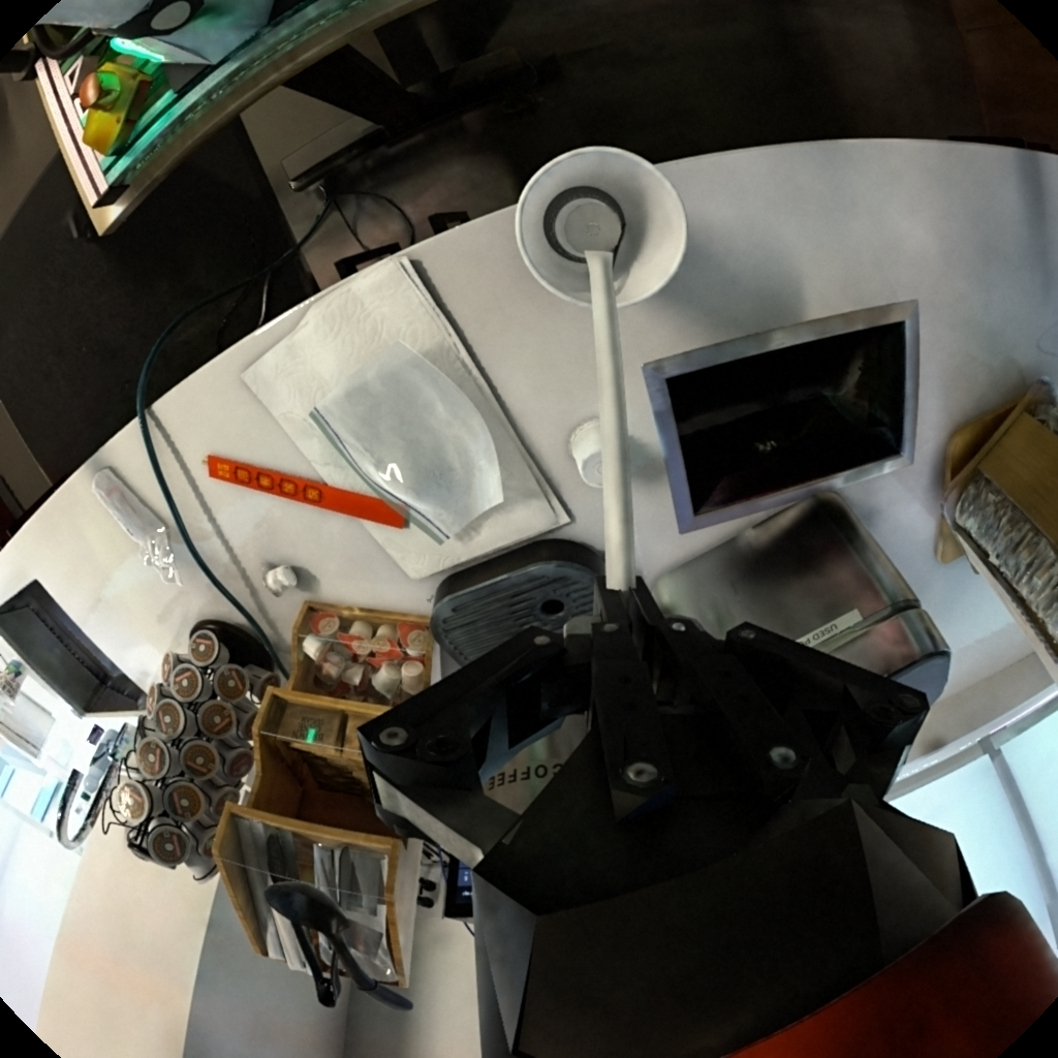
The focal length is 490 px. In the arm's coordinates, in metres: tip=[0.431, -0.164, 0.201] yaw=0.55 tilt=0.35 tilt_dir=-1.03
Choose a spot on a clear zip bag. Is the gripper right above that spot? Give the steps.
Clear zip bag: pixel (445, 477)
Where the gripper would land: (569, 367)
Offset right in the picture ≈ -0.104 m
Offset up in the picture ≈ -0.091 m
Picture right, in the arm's axes = (cos(yaw), sin(yaw)) = (cos(0.55), sin(0.55)) = (0.853, 0.523)
Picture up, in the arm's axes = (-sin(yaw), cos(yaw)) = (-0.523, 0.853)
Move = offset right * picture right + offset up * picture up = -0.104 * (0.853, 0.523) + (-0.091) * (-0.523, 0.853) = (-0.041, -0.132) m
Goal = tip + move = (0.431, -0.164) + (-0.041, -0.132) = (0.390, -0.296) m
Length of the move = sqrt((-0.041)^2 + (-0.132)^2) = 0.138 m
Lined up (within 0.02 m)? 0.138 >= 0.02, so no
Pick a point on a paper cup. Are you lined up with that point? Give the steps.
Paper cup: pixel (582, 173)
Where the gripper would land: (569, 367)
Offset right in the picture ≈ -0.002 m
Offset up in the picture ≈ 0.152 m
Picture right, in the arm's axes = (cos(yaw), sin(yaw)) = (cos(0.55), sin(0.55)) = (0.853, 0.523)
Picture up, in the arm's axes = (-sin(yaw), cos(yaw)) = (-0.523, 0.853)
Move = offset right * picture right + offset up * picture up = -0.002 * (0.853, 0.523) + 0.152 * (-0.523, 0.853) = (-0.081, 0.129) m
Goal = tip + move = (0.431, -0.164) + (-0.081, 0.129) = (0.350, -0.035) m
Length of the move = sqrt((-0.081)^2 + 0.129^2) = 0.152 m
Lined up (within 0.02 m)? 0.152 >= 0.02, so no
